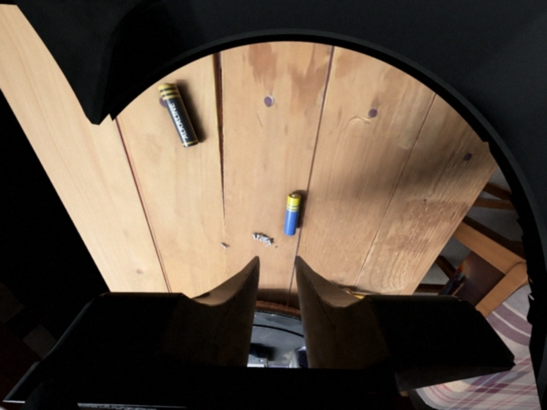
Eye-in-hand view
I'm wondering how far pixel (x=201, y=112) is from pixel (x=44, y=233). Use millimetres.
They're about 831mm apart.
Pixel (x=76, y=168) — depth, in millimetres?
Roughly 192mm from the viewpoint.
What's the range from the camera to pixel (x=201, y=112), in millimetres?
Estimated at 165mm.
